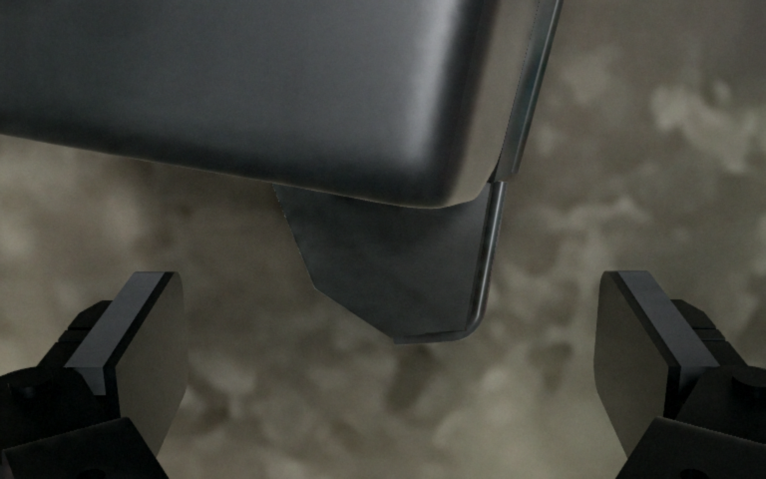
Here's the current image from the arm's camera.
How far above or below the gripper's pointing line is pixel (535, 31) in the wrist camera image? Reply in plain English. Answer: In the tool frame, the up-or-down offset from the tool line to pixel (535, 31) is 4.2 cm up.
How far above or below the gripper's pointing line is pixel (296, 193) in the wrist camera image? Reply in plain English. Answer: In the tool frame, the up-or-down offset from the tool line to pixel (296, 193) is 0.3 cm up.
Is pixel (409, 252) less than 3.2 cm from where the fingers end? True or false? Answer: False
How far is pixel (296, 193) displaced sideways from the gripper fingers? Reply in plain English. Answer: The left-right offset of pixel (296, 193) with respect to the end effector is 2.2 cm to the left.
Operator check: pixel (535, 31) left or right of TCP? Reply in plain English. Answer: The lateral correction needed for pixel (535, 31) is to the right.
Along the approach direction, how far must the gripper still advance to reach pixel (296, 193)? Reply in plain English. Answer: The approach depth from the fingertips to pixel (296, 193) is about 6.9 cm.
